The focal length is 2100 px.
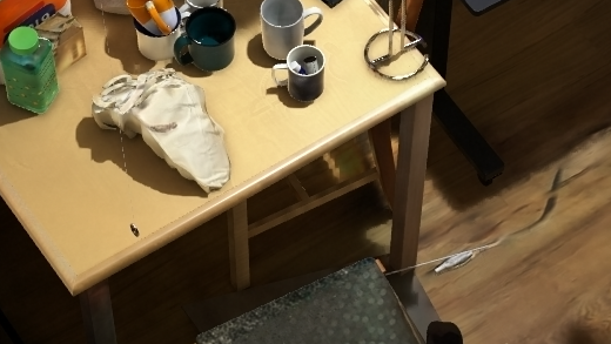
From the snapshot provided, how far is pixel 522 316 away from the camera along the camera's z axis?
490.1 centimetres

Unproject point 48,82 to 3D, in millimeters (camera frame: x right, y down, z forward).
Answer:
(-514, -179, 4232)

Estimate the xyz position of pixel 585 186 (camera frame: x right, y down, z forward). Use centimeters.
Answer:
(68.4, 3.5, 509.9)

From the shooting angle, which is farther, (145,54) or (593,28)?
(593,28)

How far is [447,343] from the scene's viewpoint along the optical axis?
428.5 centimetres

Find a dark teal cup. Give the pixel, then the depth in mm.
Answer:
[212,47], 4256 mm

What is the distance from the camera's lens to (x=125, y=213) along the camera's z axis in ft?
13.606

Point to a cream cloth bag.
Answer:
(197,144)

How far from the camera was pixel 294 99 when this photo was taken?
429.6cm

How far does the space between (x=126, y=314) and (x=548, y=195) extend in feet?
3.471

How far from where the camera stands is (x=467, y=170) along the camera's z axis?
5.124 meters

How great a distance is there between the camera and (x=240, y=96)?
4299mm

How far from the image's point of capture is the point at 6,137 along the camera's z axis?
4.245 meters

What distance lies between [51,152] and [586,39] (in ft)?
5.536

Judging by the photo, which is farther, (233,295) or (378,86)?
(233,295)

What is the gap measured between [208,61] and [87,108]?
0.864ft

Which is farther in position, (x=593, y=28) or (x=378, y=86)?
(x=593, y=28)

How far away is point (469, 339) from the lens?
4.868 m

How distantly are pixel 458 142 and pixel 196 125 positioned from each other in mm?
1063
